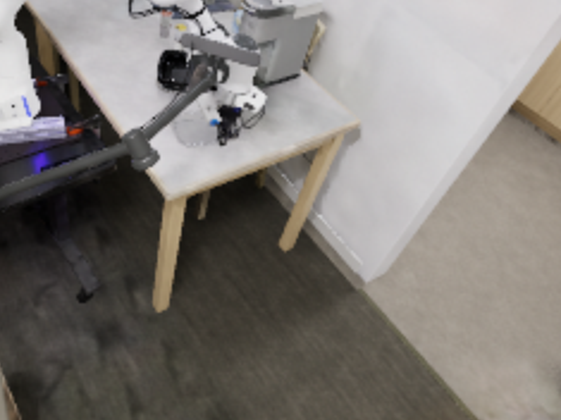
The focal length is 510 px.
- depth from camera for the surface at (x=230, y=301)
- About 2.05 m
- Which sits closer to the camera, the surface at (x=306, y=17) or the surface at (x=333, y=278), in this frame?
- The surface at (x=306, y=17)
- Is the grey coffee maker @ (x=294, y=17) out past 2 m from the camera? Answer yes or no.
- No
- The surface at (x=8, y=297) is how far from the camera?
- About 1.79 m
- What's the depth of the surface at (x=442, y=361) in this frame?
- About 2.14 m
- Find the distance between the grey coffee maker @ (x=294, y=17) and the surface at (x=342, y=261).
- About 1.13 m
